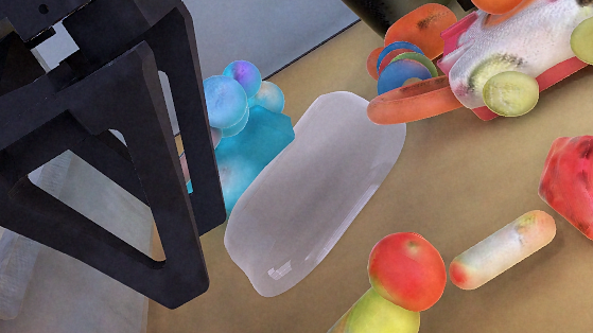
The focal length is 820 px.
In this picture, how far from the camera is the orange ring rattle at 408,90?
=> 40.3 centimeters
What's the depth to the translucent plastic lid at 276,249?
=> 40.4 centimeters
Estimate the distance from the camera to the point at 49,291.
=> 39.0 centimeters
Could you tell me how far apart the translucent plastic lid at 276,249 and the orange ring rattle at 408,90 really are?
=> 10.2 centimeters
The point at 11,205 — depth?
=> 22.4 centimeters
Report the depth difference of the point at 131,226 with respect to the point at 447,101.
=> 13.4 centimeters
Is the point at 228,16 in excess of 50 centimeters from the lens?
=> yes
